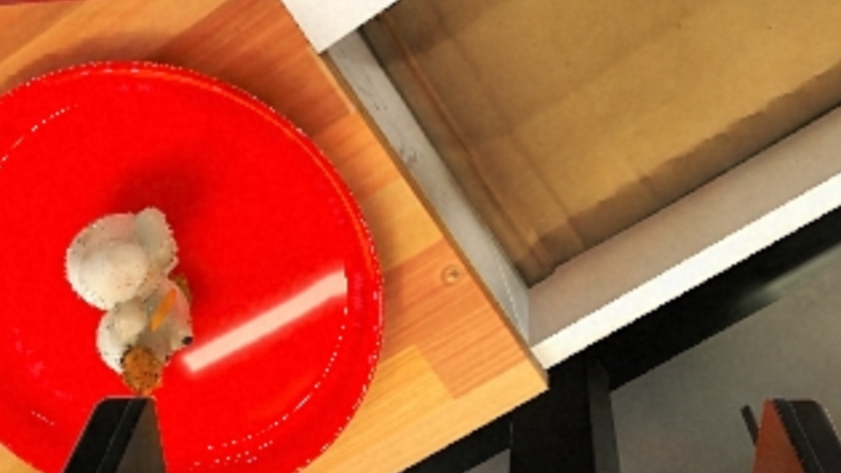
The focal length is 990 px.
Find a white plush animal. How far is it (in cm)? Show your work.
Location: (134, 273)
Edge pixels: (104, 216), (164, 365)
Size in the image = √((164 − 104)² + (365 − 216)²) = 161 px
Physical size ≈ 5.8 cm
Distance = focal length × physical size ÷ size in the image = 990 × 5.8 ÷ 161 = 35.7 cm
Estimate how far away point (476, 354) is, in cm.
39.6
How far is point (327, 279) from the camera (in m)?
0.388
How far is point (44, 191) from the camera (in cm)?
38.5
